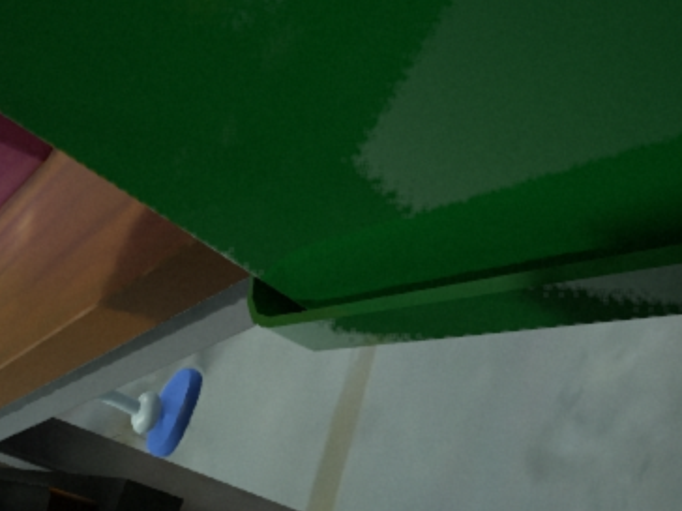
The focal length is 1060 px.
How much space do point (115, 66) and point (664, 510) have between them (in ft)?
4.33

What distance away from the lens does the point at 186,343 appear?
354mm

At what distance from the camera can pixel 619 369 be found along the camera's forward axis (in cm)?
150.4

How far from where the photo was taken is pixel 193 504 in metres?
0.66

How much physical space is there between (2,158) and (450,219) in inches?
18.46

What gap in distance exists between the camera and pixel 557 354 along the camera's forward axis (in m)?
1.65

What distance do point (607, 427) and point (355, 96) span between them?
144.8 centimetres

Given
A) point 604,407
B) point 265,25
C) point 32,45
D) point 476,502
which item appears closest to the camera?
point 265,25

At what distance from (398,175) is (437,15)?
0.03 m

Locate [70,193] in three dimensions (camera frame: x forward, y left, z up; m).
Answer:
(0.429, 0.108, 0.025)

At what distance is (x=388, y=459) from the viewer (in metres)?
1.94

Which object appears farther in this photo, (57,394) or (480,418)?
(480,418)

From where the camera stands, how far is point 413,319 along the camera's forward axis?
0.12m

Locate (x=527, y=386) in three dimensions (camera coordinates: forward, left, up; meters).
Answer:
(1.676, -0.298, -0.210)

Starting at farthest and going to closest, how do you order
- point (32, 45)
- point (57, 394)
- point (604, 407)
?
point (604, 407), point (57, 394), point (32, 45)

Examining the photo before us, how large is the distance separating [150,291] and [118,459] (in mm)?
385

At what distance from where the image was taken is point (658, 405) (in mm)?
1403

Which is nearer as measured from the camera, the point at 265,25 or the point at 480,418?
the point at 265,25

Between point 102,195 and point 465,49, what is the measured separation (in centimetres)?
30.1

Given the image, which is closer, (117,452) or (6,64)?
(6,64)

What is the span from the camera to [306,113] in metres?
0.10

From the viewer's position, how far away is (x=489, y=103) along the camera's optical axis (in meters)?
0.09

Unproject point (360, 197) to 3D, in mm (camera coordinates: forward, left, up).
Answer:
(114, -2, 6)
